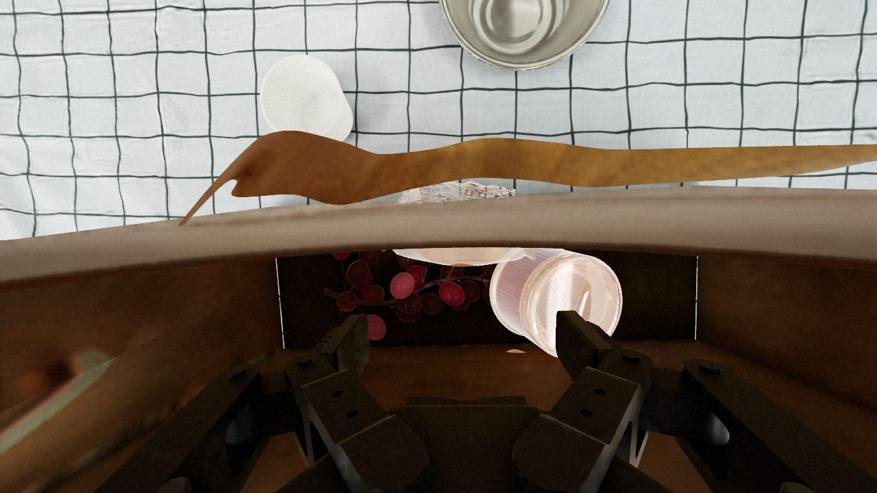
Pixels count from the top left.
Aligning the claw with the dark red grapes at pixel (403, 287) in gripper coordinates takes 0.043 m to the left and 0.013 m down.
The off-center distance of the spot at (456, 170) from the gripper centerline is 0.002 m to the left.
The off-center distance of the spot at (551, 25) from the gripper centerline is 0.080 m to the right.
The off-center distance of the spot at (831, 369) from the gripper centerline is 0.213 m to the right.
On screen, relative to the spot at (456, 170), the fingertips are lower.
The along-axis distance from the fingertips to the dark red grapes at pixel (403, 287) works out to 0.098 m.
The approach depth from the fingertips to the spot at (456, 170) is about 0.024 m.
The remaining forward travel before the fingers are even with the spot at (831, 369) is 0.034 m.
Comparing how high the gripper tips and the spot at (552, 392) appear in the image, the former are higher.
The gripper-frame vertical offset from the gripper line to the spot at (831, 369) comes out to 0.037 m down.
